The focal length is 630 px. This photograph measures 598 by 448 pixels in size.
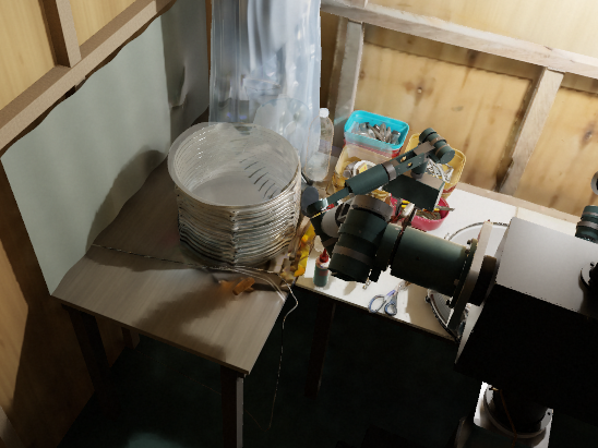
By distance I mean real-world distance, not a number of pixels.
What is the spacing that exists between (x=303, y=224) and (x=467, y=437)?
77.9 cm

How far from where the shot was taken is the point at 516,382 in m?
1.108

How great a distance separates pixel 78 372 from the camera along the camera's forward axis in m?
2.181

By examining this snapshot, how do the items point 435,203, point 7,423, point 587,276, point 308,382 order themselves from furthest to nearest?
point 308,382 > point 7,423 > point 435,203 > point 587,276

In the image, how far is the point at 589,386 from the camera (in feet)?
3.409

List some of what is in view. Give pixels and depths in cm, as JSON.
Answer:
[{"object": "turquoise tub", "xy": [379, 121], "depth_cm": 216.2}, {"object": "clear plastic bottle", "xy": [323, 131], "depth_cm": 191.1}, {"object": "plastic tub", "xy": [355, 135], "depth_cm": 203.5}]

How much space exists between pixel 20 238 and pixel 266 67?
81.9cm

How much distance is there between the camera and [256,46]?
1.786 meters

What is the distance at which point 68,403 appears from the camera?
7.173 feet

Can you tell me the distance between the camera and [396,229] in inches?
43.37

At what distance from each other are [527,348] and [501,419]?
28.2 centimetres

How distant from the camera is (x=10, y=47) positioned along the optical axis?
1380 millimetres

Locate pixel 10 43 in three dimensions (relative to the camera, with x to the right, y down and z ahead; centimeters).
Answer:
(-63.0, -39.6, 137.6)

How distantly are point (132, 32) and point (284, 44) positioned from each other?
421mm

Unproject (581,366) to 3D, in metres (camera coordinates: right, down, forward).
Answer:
(0.458, 0.232, 1.016)

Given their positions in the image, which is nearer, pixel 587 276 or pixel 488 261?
pixel 587 276

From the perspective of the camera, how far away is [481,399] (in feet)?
4.275

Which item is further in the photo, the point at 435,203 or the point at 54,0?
the point at 435,203
